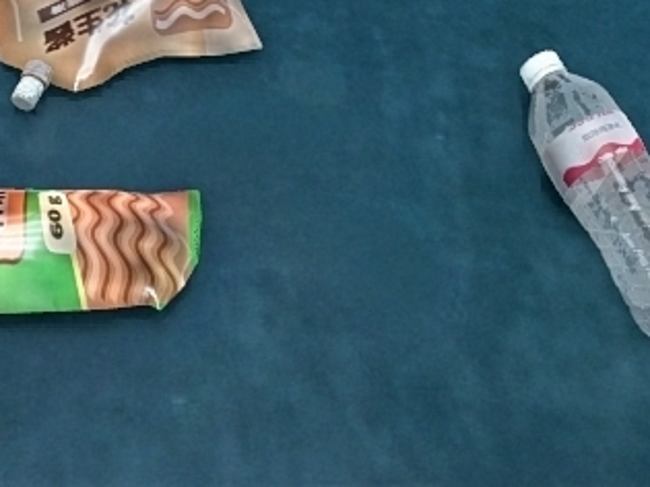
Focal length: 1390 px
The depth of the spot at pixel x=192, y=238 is 912 mm.
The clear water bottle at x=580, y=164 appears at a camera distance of 948 mm.
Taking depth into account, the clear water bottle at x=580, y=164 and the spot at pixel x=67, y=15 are 374 mm apart.
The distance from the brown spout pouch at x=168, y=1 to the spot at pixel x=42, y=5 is 88 mm.
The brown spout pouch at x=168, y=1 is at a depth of 985 mm.
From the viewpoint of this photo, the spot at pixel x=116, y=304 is 879 mm away.
